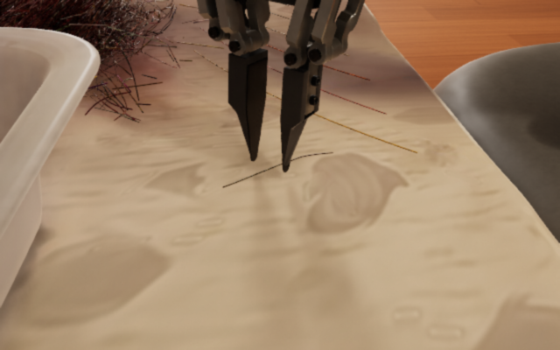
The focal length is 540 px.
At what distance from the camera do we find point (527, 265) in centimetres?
24.2

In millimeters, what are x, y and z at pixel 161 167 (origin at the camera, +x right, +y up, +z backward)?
(-67, 4, -304)

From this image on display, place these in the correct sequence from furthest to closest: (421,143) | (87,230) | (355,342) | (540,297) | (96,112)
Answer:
(96,112) > (421,143) > (87,230) > (540,297) > (355,342)

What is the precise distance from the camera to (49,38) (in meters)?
0.24

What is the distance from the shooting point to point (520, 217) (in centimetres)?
27.0

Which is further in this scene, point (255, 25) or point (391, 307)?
point (255, 25)

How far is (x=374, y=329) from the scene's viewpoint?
21.1 centimetres

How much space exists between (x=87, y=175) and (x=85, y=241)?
0.06m

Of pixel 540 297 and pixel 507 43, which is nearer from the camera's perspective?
pixel 540 297

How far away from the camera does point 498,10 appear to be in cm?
156.2

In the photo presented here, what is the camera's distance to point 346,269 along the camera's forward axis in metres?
0.24

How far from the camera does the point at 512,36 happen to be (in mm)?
1379

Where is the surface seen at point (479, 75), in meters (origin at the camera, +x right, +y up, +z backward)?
(0.199, 0.099, -0.537)

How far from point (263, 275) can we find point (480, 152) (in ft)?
0.54

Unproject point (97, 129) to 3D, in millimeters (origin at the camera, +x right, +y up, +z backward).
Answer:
(-115, 29, -340)

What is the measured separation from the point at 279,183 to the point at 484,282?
0.12m

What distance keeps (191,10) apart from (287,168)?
12.19 inches

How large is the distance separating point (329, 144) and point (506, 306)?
0.14 meters

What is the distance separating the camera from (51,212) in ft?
0.89

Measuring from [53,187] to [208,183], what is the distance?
0.08 meters

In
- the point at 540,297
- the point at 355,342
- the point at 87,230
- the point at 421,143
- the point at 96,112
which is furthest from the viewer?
the point at 96,112

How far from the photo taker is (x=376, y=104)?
373 mm

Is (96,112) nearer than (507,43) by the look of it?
Yes
